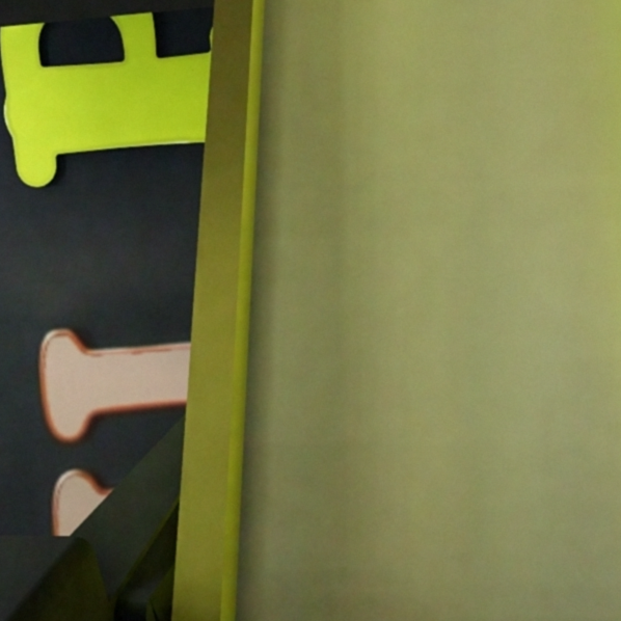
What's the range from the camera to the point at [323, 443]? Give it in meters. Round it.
around 0.03 meters
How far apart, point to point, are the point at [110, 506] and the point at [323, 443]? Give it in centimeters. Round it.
around 2 centimeters
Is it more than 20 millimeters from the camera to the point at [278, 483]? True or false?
true
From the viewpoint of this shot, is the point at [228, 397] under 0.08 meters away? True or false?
true
